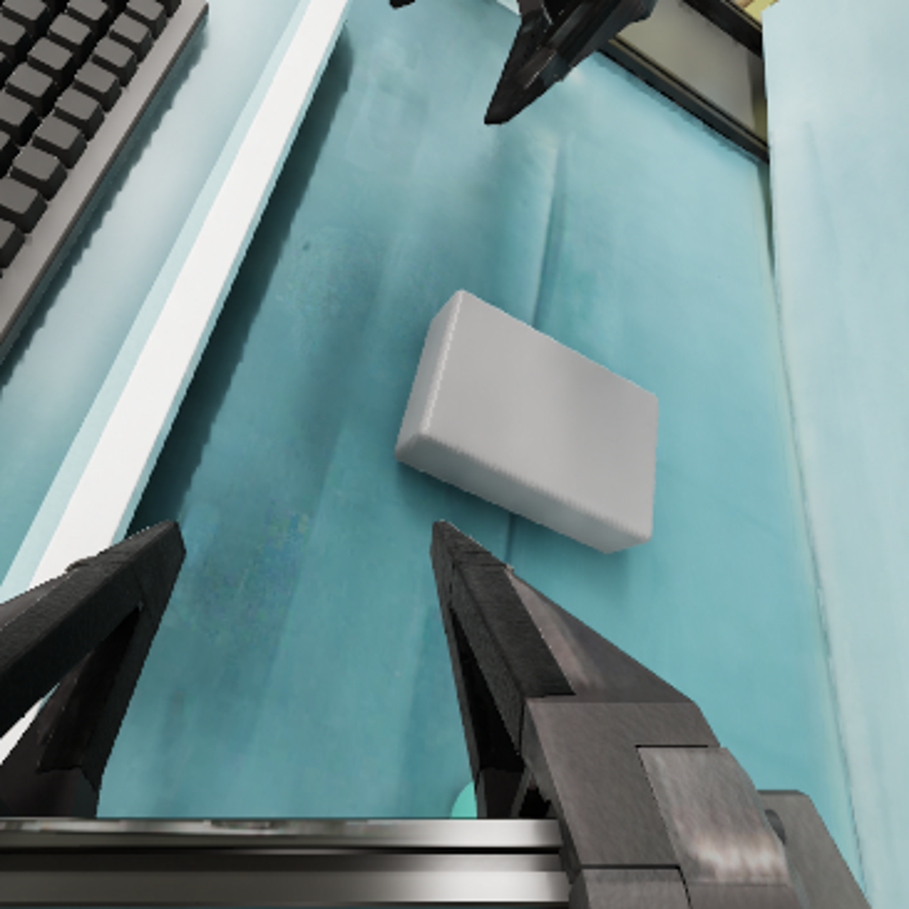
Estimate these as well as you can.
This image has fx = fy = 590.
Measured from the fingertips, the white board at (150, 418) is 8.4 cm away.
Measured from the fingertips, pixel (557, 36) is 25.9 cm away.
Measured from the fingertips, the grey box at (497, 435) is 14.2 cm away.
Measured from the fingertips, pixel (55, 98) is 23.9 cm away.
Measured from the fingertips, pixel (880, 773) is 36.3 cm away.
